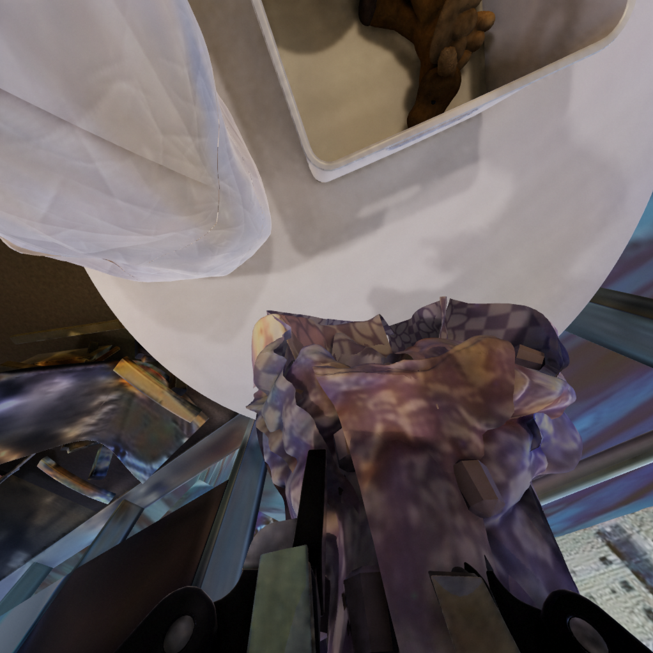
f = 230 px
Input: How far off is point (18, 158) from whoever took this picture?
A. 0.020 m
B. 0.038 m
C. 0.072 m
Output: C
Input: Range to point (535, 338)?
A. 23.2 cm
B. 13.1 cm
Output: B
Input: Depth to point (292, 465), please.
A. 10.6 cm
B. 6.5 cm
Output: A
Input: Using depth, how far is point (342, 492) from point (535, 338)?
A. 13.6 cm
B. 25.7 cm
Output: A
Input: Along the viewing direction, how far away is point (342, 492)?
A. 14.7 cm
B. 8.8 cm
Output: B
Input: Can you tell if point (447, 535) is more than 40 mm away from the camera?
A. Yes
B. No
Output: A
